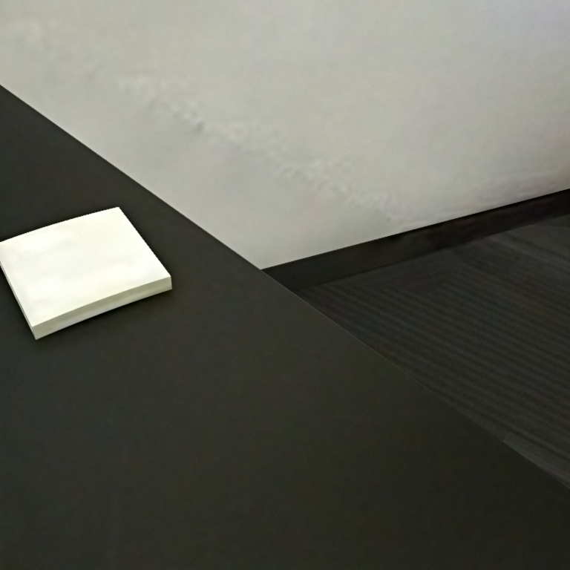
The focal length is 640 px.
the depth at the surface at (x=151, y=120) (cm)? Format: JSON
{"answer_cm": 112}
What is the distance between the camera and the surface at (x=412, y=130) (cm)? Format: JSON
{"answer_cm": 139}
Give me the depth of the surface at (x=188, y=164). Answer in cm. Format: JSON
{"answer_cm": 121}
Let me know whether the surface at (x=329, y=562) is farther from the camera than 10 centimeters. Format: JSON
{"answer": true}
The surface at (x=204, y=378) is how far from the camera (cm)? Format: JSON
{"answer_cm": 31}
